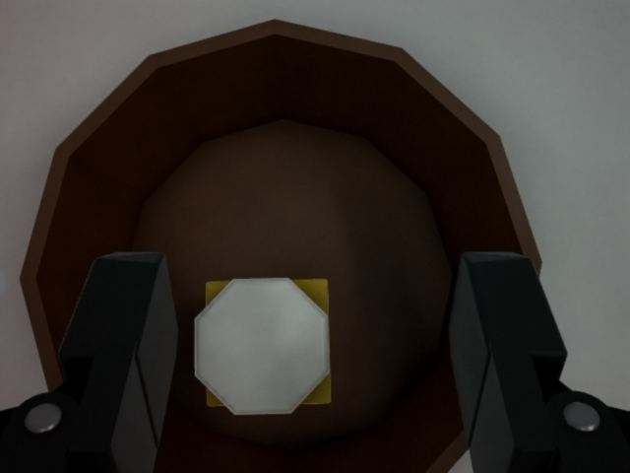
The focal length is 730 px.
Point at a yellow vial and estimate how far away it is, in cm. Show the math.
Location: (267, 342)
Edges: (194, 347), (329, 344)
Size in the image = sqrt((329 - 194)^2 + (347 - 344)^2) = 135 px
True size ≈ 1.9 cm
Depth = focal length * true size / size in the image = 730 * 1.9 / 135 = 10.3 cm
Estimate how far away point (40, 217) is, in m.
0.13
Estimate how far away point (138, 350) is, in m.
0.08
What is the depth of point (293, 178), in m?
0.17
